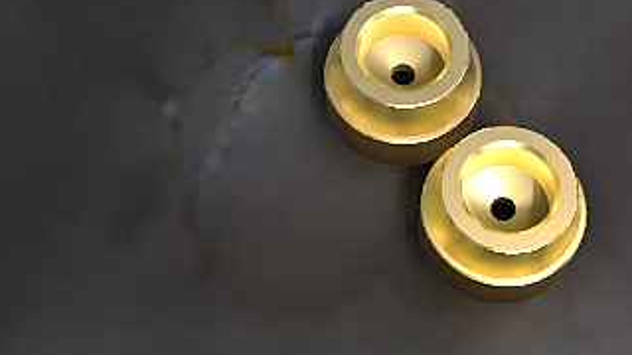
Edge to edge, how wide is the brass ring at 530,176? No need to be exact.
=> approximately 0.04 meters
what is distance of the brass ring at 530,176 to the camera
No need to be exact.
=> approximately 0.29 meters
